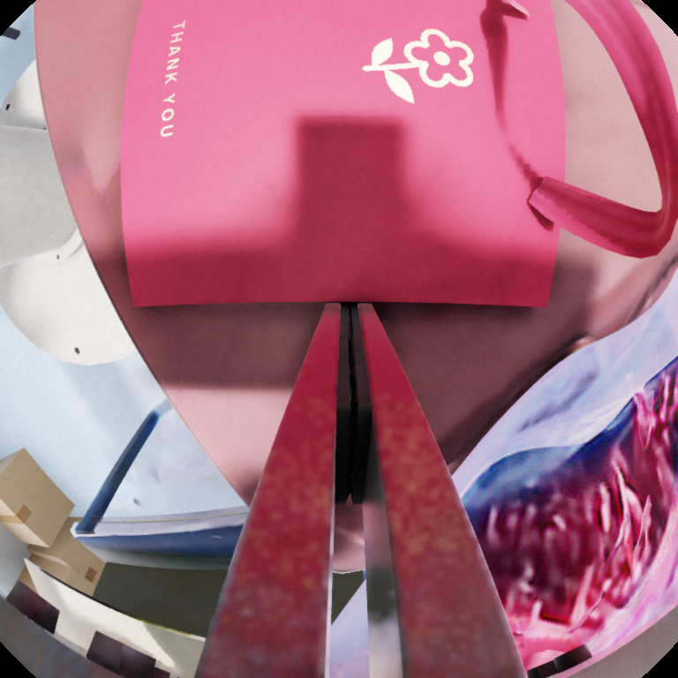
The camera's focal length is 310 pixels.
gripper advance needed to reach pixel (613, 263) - 0.2 inches
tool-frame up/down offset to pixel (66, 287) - 0.6 inches down
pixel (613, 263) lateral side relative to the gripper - Right
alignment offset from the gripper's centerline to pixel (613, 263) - 4.1 inches to the right, then 1.2 inches up
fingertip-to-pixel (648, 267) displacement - 5.2 inches to the right, then 1.3 inches up, then 0.3 inches forward
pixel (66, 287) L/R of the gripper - Left
